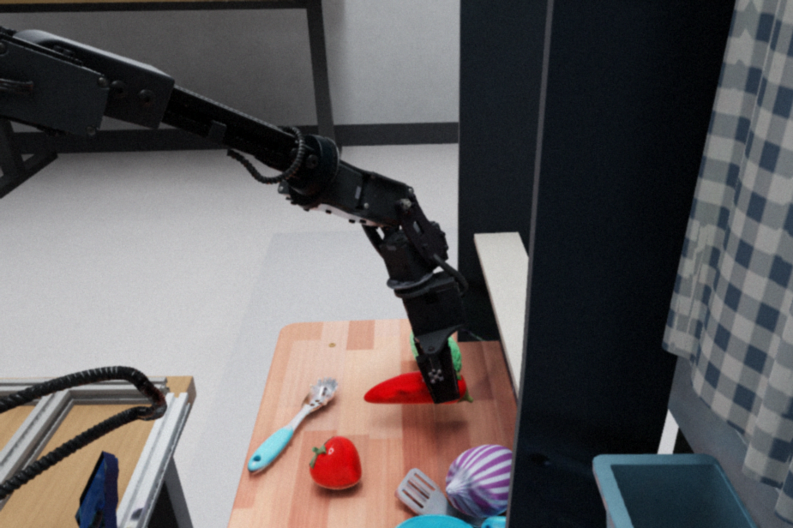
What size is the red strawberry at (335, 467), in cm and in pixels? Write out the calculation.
True size ≈ 4.1 cm
Opposite edges: (335, 436), (335, 489)
Size in pixels = 489 - 436 = 53 px
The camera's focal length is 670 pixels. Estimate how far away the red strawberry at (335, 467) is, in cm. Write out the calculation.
Depth = focal length × true size / size in pixels = 670 × 4.1 / 53 = 51.8 cm
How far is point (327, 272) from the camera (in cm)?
207.5
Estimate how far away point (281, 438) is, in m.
0.581
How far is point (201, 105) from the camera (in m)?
0.372
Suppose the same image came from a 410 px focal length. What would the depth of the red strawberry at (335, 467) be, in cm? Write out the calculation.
Depth = focal length × true size / size in pixels = 410 × 4.1 / 53 = 31.7 cm
